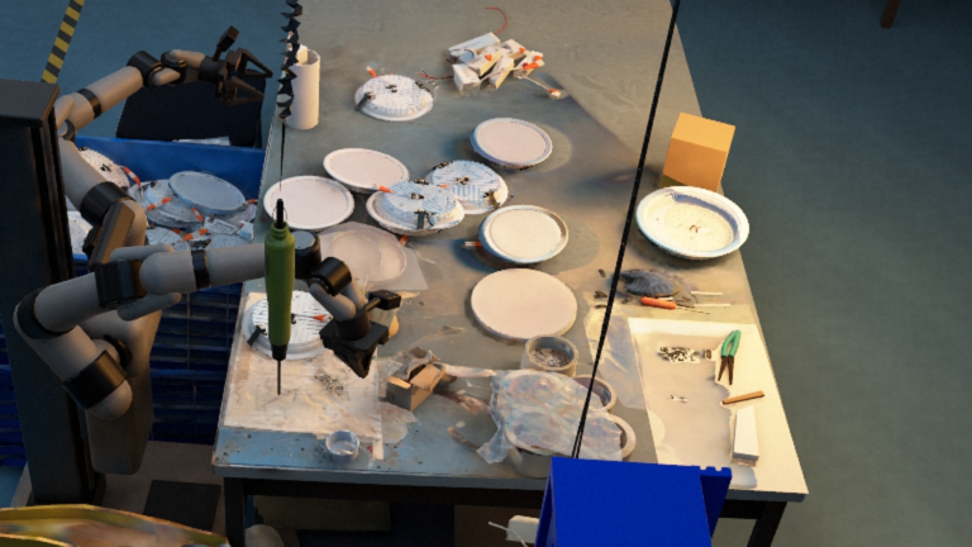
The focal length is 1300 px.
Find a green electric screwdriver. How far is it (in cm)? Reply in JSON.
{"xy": [274, 242], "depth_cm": 185.1}
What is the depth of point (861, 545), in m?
3.164
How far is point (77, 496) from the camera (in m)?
2.630
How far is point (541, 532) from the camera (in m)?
1.665
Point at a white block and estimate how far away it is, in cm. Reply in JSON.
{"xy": [746, 419], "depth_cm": 224.8}
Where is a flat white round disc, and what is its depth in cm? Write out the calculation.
Position in the image: (527, 312)
Edges: (470, 305), (576, 305)
Apparent size = 576 - 470 = 106 px
Physical size: about 19.9 cm
Depth = focal length * physical size / apparent size = 1300 * 19.9 / 106 = 244.1 cm
